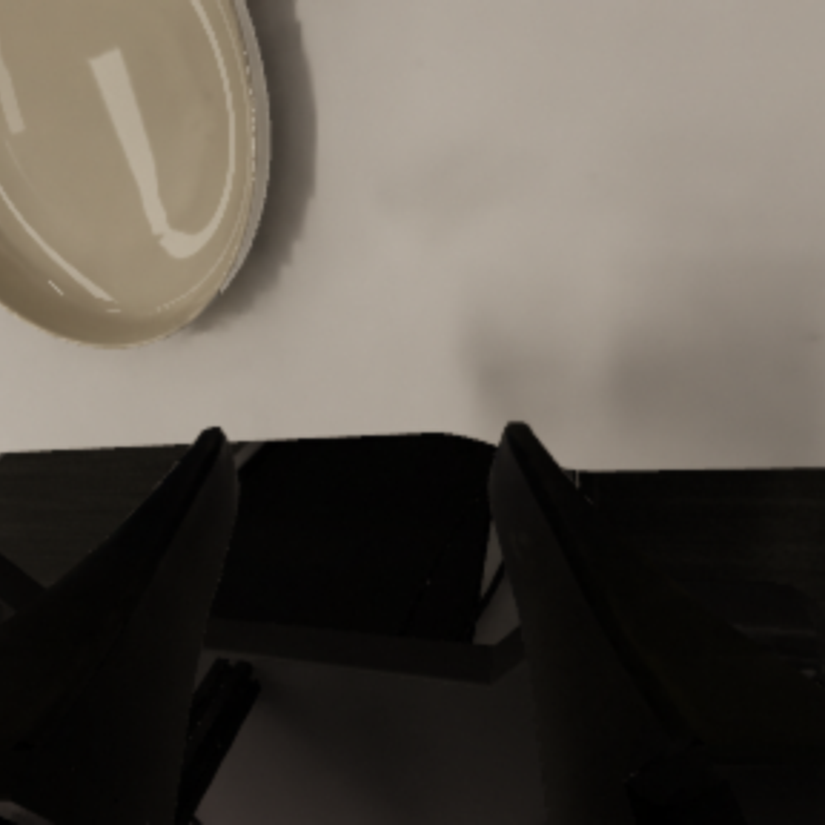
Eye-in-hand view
How far must the arm move sideways so the gripper is aligned with the spot at <230, 385> (centimeters)? A rough figure will do. Reply in plain English. Answer: To be in line with the spot at <230, 385>, the fingertips should slide 8 cm to the left.
fingers to the spot at <391, 345> how far
(Unit: centimeters) A rough figure will do. Reply in plain English. Answer: Distance from the fingertips to the spot at <391, 345>: 13 cm.
